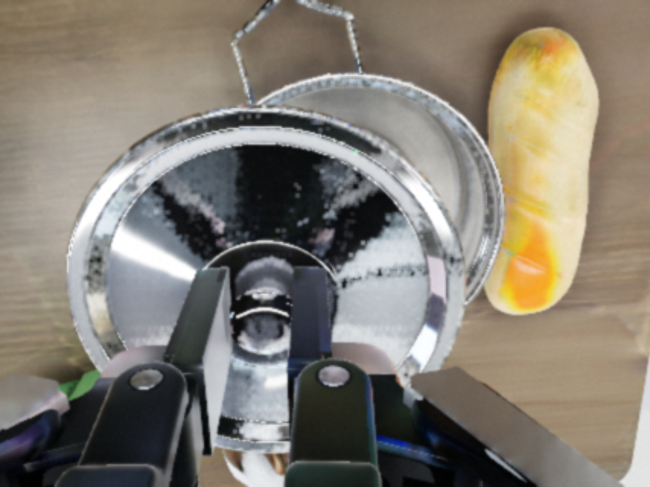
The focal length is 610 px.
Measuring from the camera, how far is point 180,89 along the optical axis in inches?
7.98

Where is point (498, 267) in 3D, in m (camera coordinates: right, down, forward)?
(0.062, 0.008, 0.217)

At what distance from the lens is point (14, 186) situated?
0.712 ft

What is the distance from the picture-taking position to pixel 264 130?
0.428ft

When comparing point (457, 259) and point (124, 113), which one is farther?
point (124, 113)

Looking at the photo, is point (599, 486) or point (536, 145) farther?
point (536, 145)

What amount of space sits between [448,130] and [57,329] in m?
0.172

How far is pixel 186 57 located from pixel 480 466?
16.1 centimetres

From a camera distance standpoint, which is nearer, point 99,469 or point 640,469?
point 99,469

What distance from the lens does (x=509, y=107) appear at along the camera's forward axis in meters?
0.189

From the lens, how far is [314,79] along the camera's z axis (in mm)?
172

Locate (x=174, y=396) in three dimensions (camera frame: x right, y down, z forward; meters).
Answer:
(-0.023, 0.023, 0.093)

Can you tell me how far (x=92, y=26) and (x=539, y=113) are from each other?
0.470 ft

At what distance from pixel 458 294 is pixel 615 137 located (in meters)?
0.105

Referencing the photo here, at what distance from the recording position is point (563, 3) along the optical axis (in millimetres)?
193

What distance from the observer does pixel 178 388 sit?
9.5cm

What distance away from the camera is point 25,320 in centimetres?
24.2
